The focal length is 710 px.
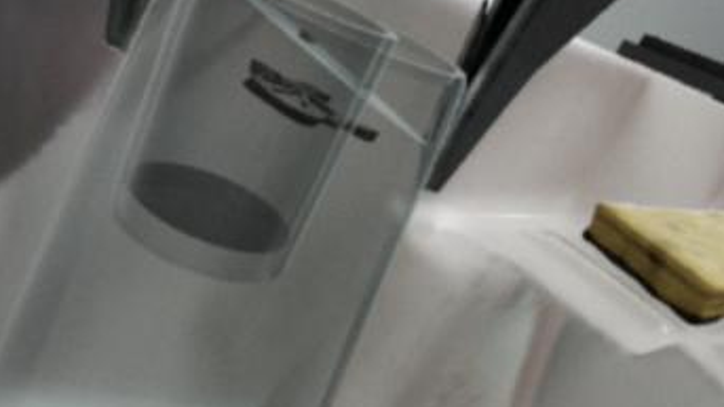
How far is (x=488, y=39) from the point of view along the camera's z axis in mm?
190

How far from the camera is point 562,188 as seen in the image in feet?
1.080

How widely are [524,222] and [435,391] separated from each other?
83 mm

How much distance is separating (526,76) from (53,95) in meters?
0.147

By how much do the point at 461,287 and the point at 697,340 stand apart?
9.3 centimetres

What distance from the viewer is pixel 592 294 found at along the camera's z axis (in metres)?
0.272

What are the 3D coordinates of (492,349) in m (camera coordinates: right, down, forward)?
(0.051, 0.058, 0.285)

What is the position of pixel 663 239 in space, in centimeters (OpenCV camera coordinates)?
(11.5, 1.4, 28.6)

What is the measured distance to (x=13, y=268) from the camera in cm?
24.0

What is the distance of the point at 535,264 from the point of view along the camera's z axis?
28.4 cm

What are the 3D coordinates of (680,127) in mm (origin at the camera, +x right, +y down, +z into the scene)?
(144, -34, 341)

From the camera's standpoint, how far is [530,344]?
0.893 ft

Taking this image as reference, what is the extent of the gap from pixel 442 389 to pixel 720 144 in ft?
0.590

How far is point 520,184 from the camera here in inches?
12.54

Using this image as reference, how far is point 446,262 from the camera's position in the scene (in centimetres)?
30.4

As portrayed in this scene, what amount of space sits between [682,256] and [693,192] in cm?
10.1

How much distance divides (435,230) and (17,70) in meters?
0.173

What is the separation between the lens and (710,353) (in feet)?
0.744
